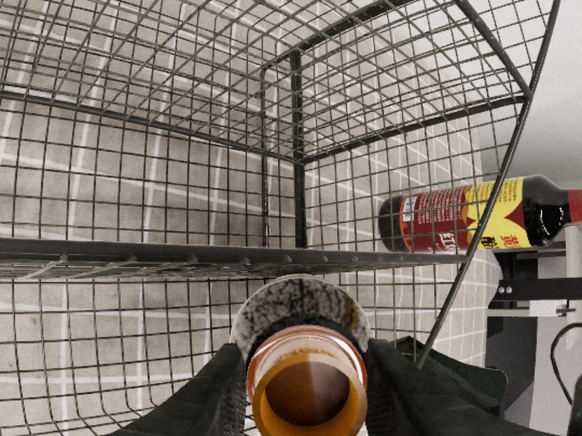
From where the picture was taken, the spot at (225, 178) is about 27.4 cm away.
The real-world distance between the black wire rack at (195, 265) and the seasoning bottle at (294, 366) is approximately 3.5 cm.
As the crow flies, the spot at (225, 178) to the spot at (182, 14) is 12.7 cm.
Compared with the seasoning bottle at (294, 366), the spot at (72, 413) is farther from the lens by 8.5 cm.
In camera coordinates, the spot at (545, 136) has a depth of 80.2 cm.
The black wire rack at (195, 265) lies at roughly 9.5 cm from the camera.
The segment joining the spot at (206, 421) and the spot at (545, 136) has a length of 98.9 cm.
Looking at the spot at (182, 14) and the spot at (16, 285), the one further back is the spot at (182, 14).
